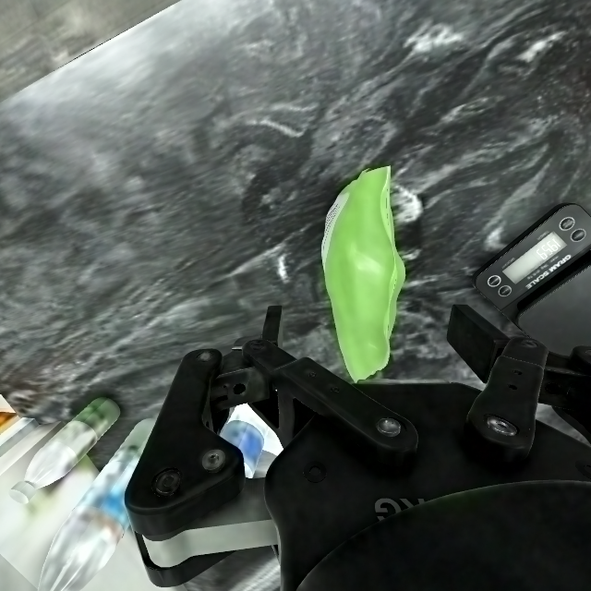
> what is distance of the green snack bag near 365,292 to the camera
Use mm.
205
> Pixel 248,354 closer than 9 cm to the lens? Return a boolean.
false
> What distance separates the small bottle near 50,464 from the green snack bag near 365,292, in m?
0.534
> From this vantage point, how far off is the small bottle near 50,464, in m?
0.437
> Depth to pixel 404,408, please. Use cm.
8.4
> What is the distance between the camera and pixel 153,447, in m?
0.070
